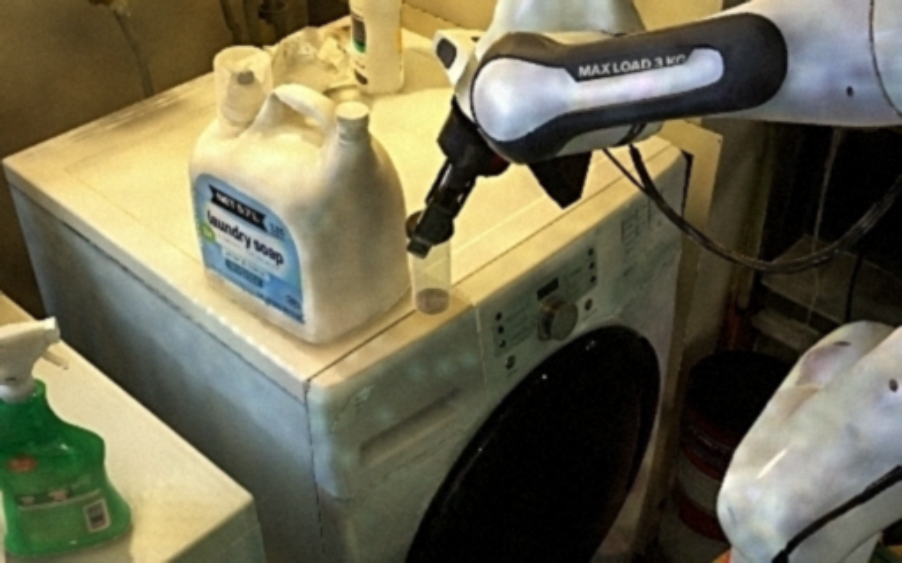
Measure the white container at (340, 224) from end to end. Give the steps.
Physical size ≈ 27.5 cm
Edge pixels: (276, 88), (324, 342)
Apparent size = √((324 - 276)² + (342 - 88)²) = 258 px
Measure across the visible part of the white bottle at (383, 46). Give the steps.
Physical size ≈ 7.9 cm
Edge pixels: (350, 48), (403, 46)
Apparent size = √((403 - 350)² + (48 - 46)²) = 53 px
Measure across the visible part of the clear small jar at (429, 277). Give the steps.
Physical size ≈ 4.0 cm
Edge pixels: (412, 277), (450, 277)
Apparent size = 450 - 412 = 38 px
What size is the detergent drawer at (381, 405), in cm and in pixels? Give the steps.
Physical size ≈ 23.1 cm
Edge pixels: (312, 449), (480, 344)
Apparent size = √((480 - 312)² + (449 - 344)²) = 198 px
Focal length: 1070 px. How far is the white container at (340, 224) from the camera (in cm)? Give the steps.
Distance from the camera = focal length × physical size / apparent size = 1070 × 27.5 / 258 = 114.1 cm
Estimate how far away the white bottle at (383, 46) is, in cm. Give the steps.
Distance from the camera = focal length × physical size / apparent size = 1070 × 7.9 / 53 = 159.5 cm
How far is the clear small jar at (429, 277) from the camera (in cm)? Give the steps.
Distance from the camera = focal length × physical size / apparent size = 1070 × 4.0 / 38 = 112.6 cm
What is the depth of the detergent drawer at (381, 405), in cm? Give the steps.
Distance from the camera = focal length × physical size / apparent size = 1070 × 23.1 / 198 = 124.8 cm
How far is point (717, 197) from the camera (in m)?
1.803
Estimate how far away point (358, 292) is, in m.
1.160
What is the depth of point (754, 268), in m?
1.011
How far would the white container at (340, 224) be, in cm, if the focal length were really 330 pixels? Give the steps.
Distance from the camera = focal length × physical size / apparent size = 330 × 27.5 / 258 = 35.2 cm
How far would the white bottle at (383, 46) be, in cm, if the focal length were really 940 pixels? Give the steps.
Distance from the camera = focal length × physical size / apparent size = 940 × 7.9 / 53 = 140.1 cm
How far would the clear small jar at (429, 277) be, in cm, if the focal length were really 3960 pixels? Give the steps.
Distance from the camera = focal length × physical size / apparent size = 3960 × 4.0 / 38 = 416.8 cm
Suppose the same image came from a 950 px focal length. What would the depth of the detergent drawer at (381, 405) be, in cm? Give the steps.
Distance from the camera = focal length × physical size / apparent size = 950 × 23.1 / 198 = 110.8 cm
